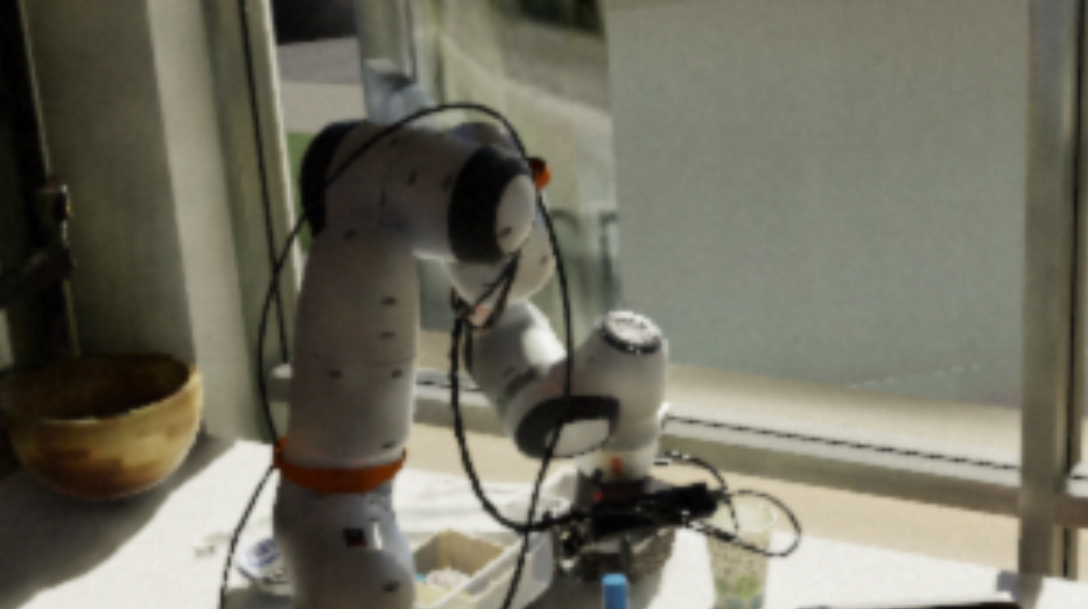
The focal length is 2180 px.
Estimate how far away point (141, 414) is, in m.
3.056
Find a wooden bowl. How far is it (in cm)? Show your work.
Pixel: (117, 453)
Edges: (10, 441), (198, 410)
Apparent span = √((198 − 10)² + (441 − 410)²) = 191 px
True span ≈ 27.1 cm
Distance from the camera = focal length × true span / apparent span = 2180 × 27.1 / 191 = 309.3 cm
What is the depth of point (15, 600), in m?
2.875
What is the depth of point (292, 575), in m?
1.911
